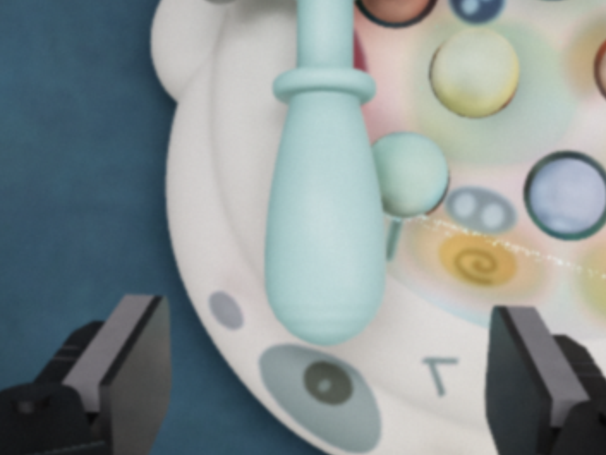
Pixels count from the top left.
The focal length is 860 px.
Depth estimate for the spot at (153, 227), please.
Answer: 287 mm
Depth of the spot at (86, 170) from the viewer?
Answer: 290 mm
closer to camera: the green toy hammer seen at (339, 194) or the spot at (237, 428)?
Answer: The green toy hammer seen at (339, 194)
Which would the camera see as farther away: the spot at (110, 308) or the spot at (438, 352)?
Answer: The spot at (110, 308)
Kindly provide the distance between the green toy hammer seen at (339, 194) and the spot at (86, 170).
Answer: 118 mm
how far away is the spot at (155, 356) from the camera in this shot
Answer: 144 mm
